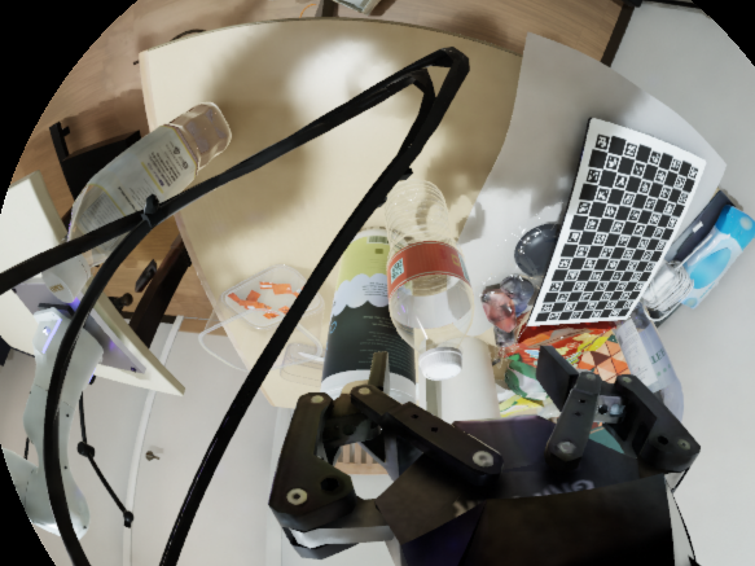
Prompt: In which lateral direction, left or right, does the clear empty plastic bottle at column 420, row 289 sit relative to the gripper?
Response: Left.

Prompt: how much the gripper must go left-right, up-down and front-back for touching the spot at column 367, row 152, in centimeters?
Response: 7.0 cm left, 14.9 cm up, 14.0 cm forward.

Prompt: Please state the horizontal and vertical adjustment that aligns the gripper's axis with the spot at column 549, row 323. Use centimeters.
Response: 18.5 cm right, 6.2 cm down.

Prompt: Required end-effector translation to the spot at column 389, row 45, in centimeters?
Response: 4.7 cm left, 23.7 cm up, 7.9 cm forward.

